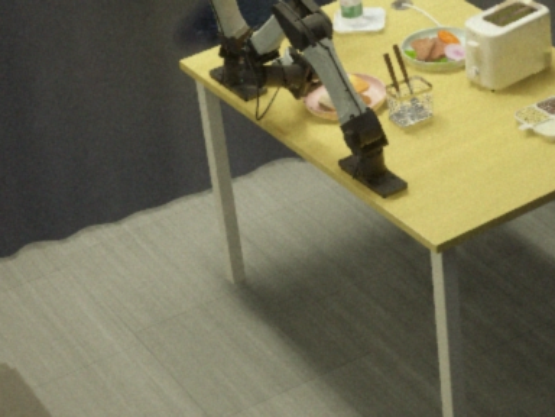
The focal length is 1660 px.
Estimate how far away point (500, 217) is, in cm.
371.1
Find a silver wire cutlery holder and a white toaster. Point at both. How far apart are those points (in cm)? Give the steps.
Silver wire cutlery holder: at (393, 119), depth ≈ 409.5 cm
White toaster: at (522, 44), depth ≈ 415.8 cm
Offset in the image plane ≈ 37.7 cm
Depth offset = 415.8 − 409.5 = 6.3 cm
Total distance = √(offset in the image plane² + depth offset²) = √(37.7² + 6.3²) = 38.2 cm
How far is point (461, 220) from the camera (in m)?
3.703
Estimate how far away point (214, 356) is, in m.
4.544
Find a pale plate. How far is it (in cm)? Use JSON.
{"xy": [409, 60], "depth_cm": 432.1}
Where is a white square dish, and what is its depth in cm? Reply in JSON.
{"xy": [372, 15], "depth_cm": 461.0}
